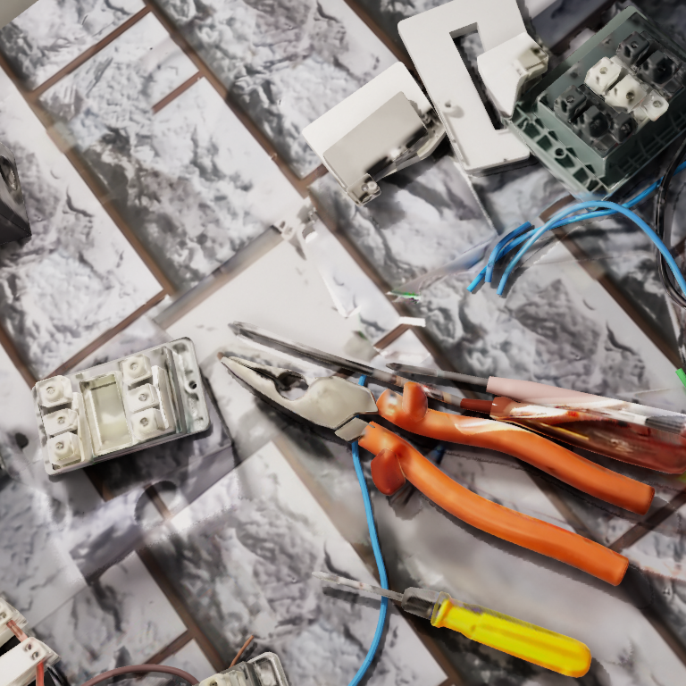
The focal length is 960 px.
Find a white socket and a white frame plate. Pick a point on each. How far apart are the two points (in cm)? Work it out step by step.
White socket: pixel (118, 397), depth ≈ 50.6 cm
White frame plate: pixel (479, 146), depth ≈ 51.7 cm
Offset in the image plane ≈ 23.3 cm
Depth offset = 51.7 − 50.6 = 1.1 cm
Straight-line distance = √(offset in the image plane² + depth offset²) = √(23.3² + 1.1²) = 23.3 cm
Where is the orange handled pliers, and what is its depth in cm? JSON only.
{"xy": [399, 455], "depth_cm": 47.8}
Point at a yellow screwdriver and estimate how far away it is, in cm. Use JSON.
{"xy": [534, 645], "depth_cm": 44.6}
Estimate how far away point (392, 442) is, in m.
0.480
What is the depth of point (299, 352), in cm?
50.7
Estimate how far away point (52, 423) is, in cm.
48.7
